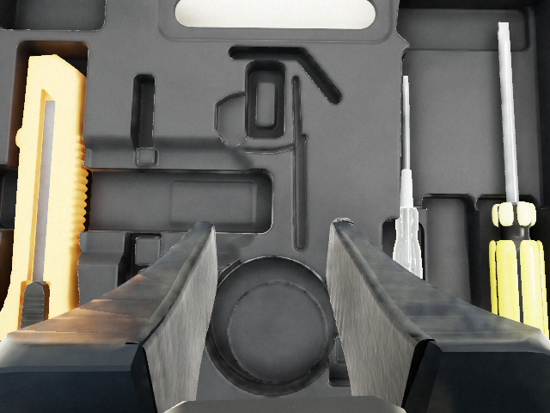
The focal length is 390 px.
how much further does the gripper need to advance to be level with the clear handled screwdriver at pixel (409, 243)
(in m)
0.04

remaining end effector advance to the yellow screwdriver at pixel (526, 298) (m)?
0.03

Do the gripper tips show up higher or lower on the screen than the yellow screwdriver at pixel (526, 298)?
higher

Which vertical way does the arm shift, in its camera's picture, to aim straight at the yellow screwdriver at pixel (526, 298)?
down

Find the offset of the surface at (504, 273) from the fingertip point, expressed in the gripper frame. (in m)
right by 0.10, down by 0.04, forward by 0.04

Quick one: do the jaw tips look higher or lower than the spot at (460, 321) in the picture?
higher

